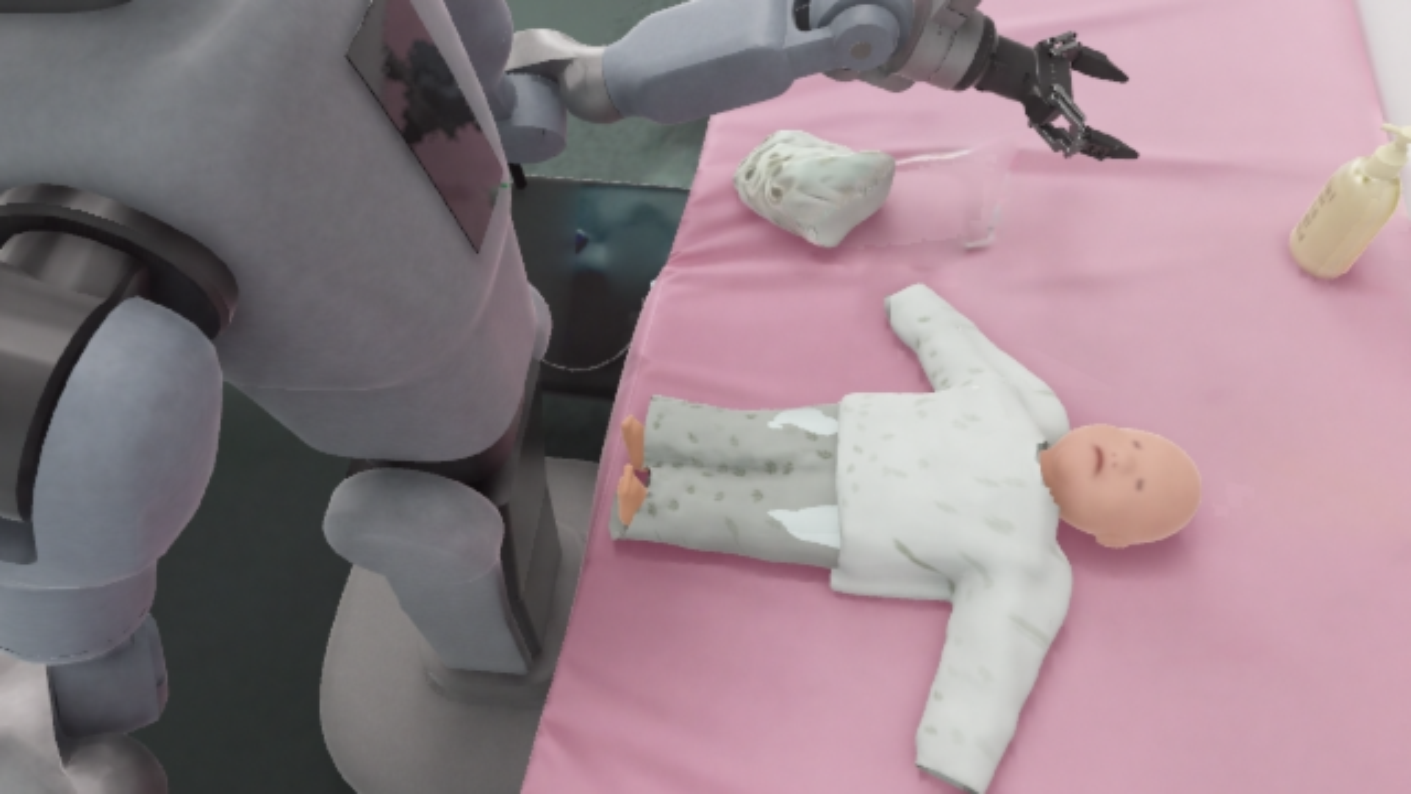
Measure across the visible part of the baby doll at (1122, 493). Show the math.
True size ≈ 10.4 cm
Edges: (1110, 425), (1131, 544)
Size in pixels = √((1131 - 1110)² + (544 - 425)²) = 121 px
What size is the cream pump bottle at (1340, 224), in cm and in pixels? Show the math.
True size ≈ 11.6 cm
Edges: (1307, 272), (1373, 178)
Size in pixels = √((1373 - 1307)² + (272 - 178)²) = 115 px
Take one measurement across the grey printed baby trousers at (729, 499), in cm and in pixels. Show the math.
True size ≈ 13.4 cm
Edges: (723, 552), (740, 410)
Size in pixels = √((740 - 723)² + (552 - 410)²) = 143 px
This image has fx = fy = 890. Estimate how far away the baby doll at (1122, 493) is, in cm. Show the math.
Distance from the camera = focal length × true size / size in pixels = 890 × 10.4 / 121 = 76.5 cm
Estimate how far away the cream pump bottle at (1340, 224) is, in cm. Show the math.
Distance from the camera = focal length × true size / size in pixels = 890 × 11.6 / 115 = 89.8 cm
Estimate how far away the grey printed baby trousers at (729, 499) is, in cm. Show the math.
Distance from the camera = focal length × true size / size in pixels = 890 × 13.4 / 143 = 83.4 cm
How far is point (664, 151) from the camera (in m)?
2.17
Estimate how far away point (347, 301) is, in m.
0.47
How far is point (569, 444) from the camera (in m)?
1.76
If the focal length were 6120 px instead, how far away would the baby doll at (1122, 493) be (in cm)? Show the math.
Distance from the camera = focal length × true size / size in pixels = 6120 × 10.4 / 121 = 526.0 cm
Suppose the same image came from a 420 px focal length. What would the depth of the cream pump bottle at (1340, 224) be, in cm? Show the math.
Distance from the camera = focal length × true size / size in pixels = 420 × 11.6 / 115 = 42.4 cm
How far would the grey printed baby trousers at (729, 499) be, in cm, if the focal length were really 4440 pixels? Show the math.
Distance from the camera = focal length × true size / size in pixels = 4440 × 13.4 / 143 = 416.1 cm
